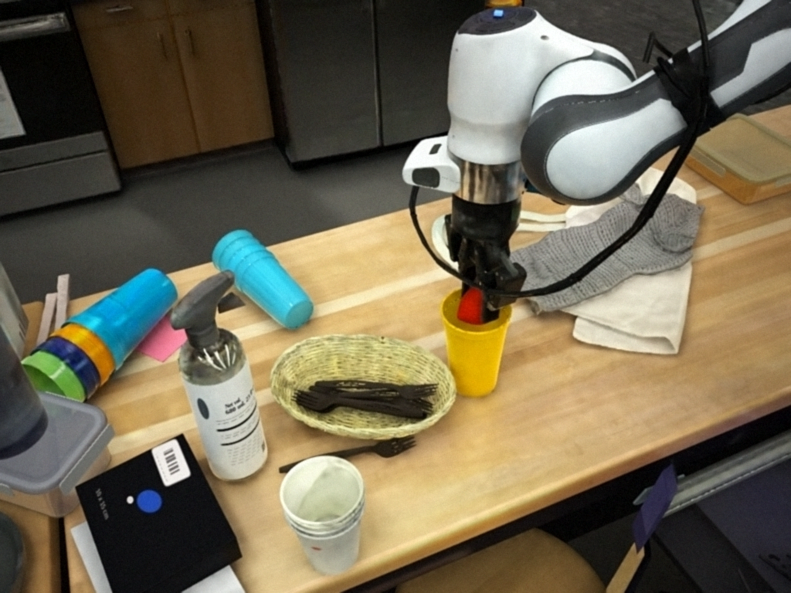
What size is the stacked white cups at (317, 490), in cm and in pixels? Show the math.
True span: about 8.1 cm
Endpoints: (280, 490), (363, 490)
Span in pixels = 363 - 280 = 83 px
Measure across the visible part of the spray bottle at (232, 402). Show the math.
True span: about 6.8 cm
Endpoints: (193, 415), (255, 396)
Span in pixels = sqrt((255 - 193)^2 + (415 - 396)^2) = 65 px
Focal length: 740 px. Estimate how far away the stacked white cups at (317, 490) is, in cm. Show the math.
Distance = focal length * true span / span in pixels = 740 * 8.1 / 83 = 72.2 cm
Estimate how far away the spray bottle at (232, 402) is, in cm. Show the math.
Distance = focal length * true span / span in pixels = 740 * 6.8 / 65 = 77.4 cm
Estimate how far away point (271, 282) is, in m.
1.053
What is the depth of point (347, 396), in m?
0.930
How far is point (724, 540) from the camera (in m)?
0.907
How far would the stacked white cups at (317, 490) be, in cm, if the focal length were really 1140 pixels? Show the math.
Distance = focal length * true span / span in pixels = 1140 * 8.1 / 83 = 111.3 cm
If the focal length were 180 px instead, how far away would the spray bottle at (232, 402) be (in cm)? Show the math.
Distance = focal length * true span / span in pixels = 180 * 6.8 / 65 = 18.8 cm
